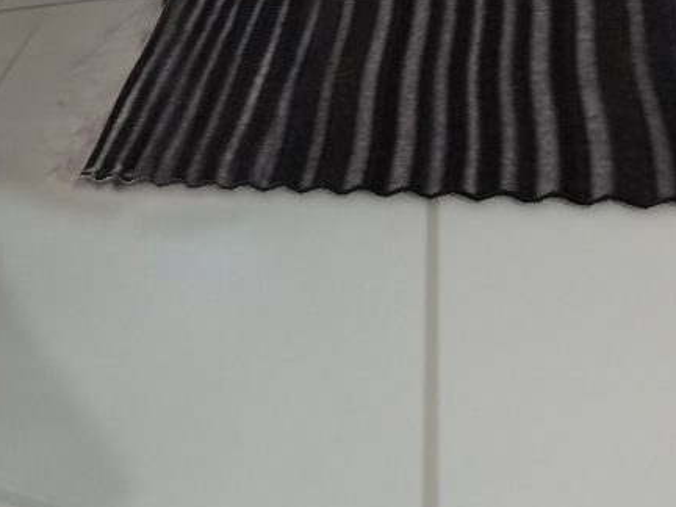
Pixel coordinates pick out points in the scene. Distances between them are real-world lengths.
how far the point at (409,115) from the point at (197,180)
Straight line: 14.3 centimeters.
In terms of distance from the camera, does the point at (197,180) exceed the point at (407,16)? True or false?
False
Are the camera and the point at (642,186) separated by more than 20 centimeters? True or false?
True
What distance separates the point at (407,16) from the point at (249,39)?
Best guess: 12.0 centimeters.
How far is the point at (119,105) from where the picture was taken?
About 42.8 centimeters from the camera.
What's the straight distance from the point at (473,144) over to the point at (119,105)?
roughly 26.3 centimeters
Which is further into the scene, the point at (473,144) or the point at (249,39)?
The point at (249,39), I'd say.
